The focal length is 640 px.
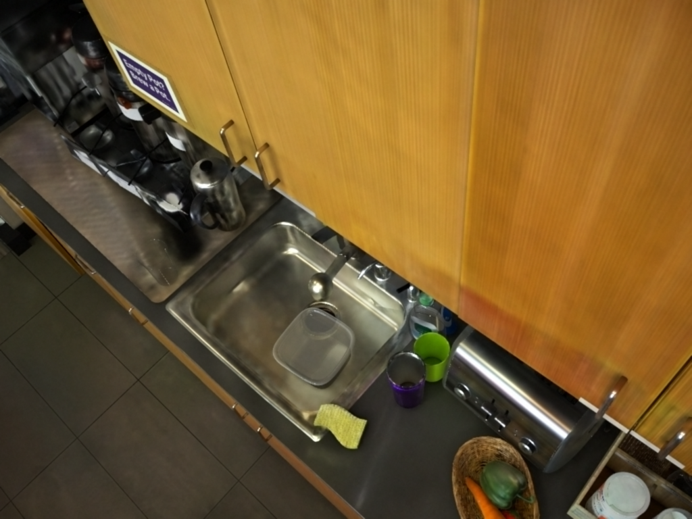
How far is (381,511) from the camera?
135.6 cm

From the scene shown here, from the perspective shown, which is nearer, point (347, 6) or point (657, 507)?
point (347, 6)

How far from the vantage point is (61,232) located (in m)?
1.867

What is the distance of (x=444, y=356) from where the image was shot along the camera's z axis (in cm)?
148.2

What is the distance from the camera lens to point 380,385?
1.505 metres

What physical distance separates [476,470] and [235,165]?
2.668 ft

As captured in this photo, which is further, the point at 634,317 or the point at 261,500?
the point at 261,500

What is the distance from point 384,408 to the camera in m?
1.475

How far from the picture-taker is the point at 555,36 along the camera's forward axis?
527mm

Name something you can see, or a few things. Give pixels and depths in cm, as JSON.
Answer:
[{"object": "purple tumbler", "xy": [407, 388], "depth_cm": 133.7}, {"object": "green vegetable", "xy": [506, 480], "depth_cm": 127.4}, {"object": "translucent plastic container", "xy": [317, 364], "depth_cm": 159.0}, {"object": "silver metal container", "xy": [209, 188], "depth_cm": 162.0}]

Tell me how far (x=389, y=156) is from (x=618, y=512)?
772 mm

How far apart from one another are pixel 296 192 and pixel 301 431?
0.592m

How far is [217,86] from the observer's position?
43.00 inches

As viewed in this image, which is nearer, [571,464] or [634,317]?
[634,317]

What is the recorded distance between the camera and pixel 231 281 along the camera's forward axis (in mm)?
1783

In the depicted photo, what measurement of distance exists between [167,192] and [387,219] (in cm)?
98.3

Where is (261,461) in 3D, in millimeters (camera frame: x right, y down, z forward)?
(-305, 724, 2307)

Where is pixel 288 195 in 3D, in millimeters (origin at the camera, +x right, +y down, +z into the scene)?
(-108, -121, 1217)
